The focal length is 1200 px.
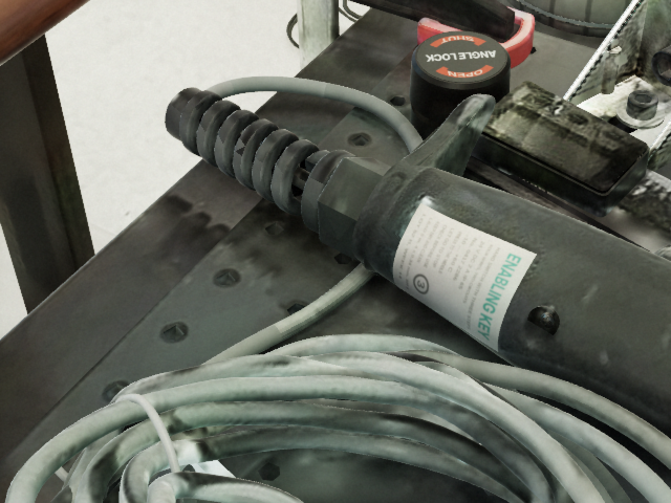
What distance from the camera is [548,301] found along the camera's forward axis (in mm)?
301

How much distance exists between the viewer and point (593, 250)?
30.4cm

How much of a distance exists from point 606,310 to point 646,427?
0.100 feet

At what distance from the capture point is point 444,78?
14.97 inches

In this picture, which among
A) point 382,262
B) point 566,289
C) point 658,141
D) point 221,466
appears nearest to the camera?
point 221,466

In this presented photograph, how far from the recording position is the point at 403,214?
0.325 meters

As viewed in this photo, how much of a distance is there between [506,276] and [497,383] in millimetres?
27

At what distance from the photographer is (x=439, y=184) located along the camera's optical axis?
0.327 m

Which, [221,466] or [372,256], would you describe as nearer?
[221,466]

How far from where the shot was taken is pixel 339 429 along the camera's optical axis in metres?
0.283

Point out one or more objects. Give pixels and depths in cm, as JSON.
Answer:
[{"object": "enabling switch", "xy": [558, 288], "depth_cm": 30.1}, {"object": "coiled grey cable", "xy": [251, 410], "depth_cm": 27.2}]

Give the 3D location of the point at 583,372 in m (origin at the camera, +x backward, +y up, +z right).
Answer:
(-0.296, -0.030, 0.061)

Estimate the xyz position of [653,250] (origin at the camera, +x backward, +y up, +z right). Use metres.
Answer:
(-0.353, 0.000, 0.094)

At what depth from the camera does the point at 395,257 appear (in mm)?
324

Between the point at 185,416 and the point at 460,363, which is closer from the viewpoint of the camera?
the point at 185,416

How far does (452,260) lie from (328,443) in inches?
2.46

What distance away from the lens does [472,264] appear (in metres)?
0.312

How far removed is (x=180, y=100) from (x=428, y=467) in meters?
0.152
